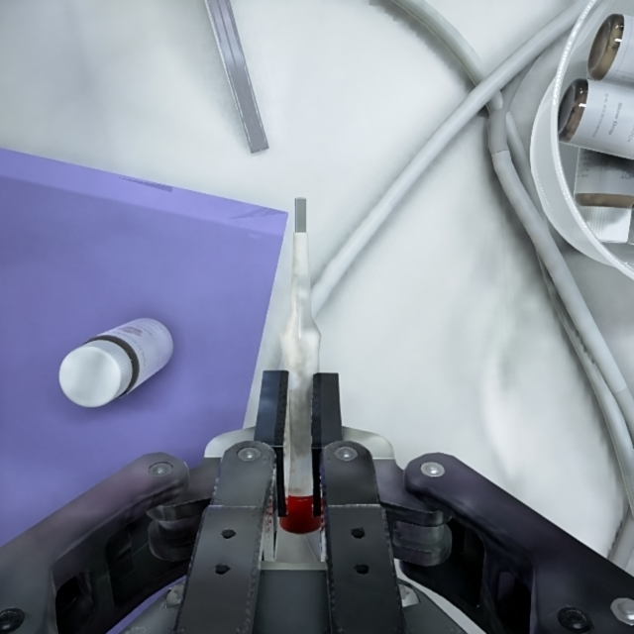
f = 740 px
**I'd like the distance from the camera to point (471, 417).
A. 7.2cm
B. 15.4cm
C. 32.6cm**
C

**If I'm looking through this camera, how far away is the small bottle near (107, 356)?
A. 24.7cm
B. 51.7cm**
A

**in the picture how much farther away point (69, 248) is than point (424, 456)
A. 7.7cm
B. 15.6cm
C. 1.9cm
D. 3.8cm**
B

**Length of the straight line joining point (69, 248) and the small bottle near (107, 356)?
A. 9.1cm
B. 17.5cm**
A

